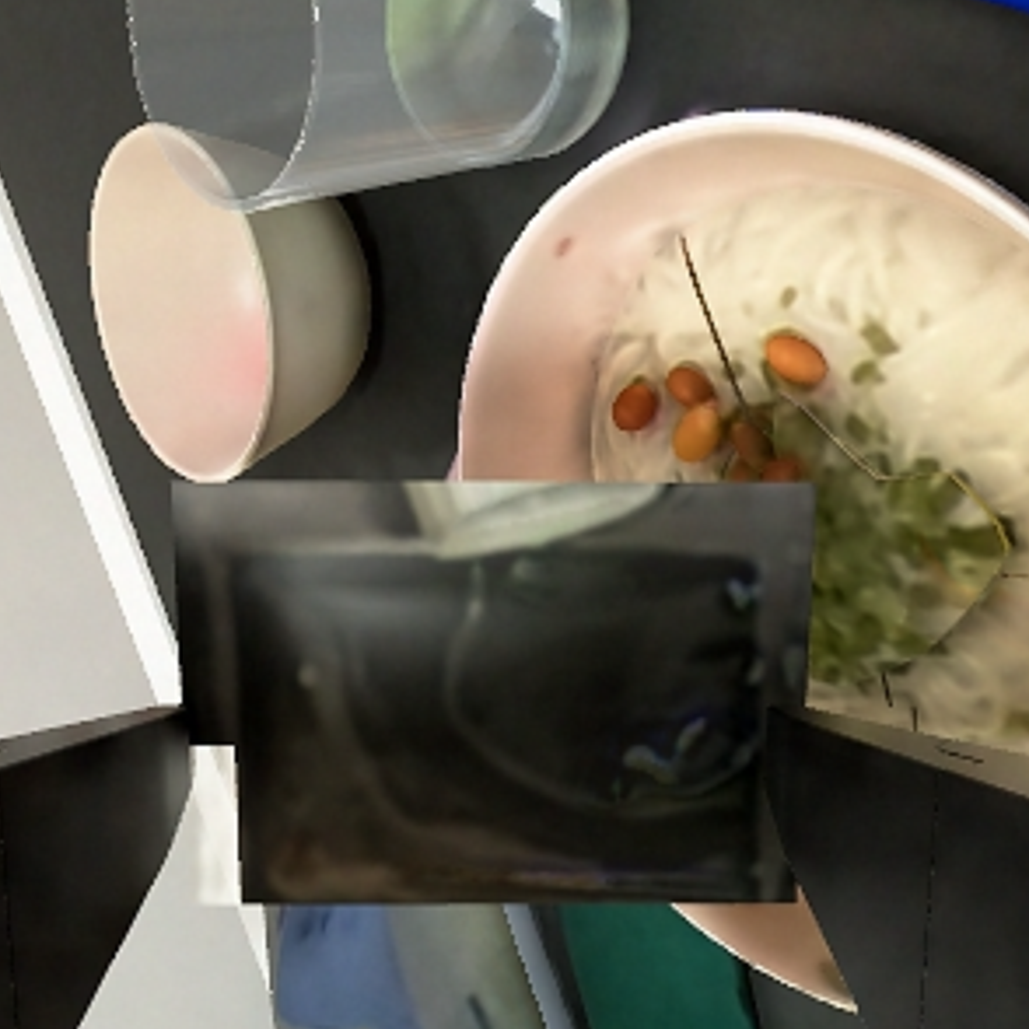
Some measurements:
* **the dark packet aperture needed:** 57 millimetres.
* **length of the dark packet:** 82 millimetres.
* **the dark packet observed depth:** 159 millimetres.
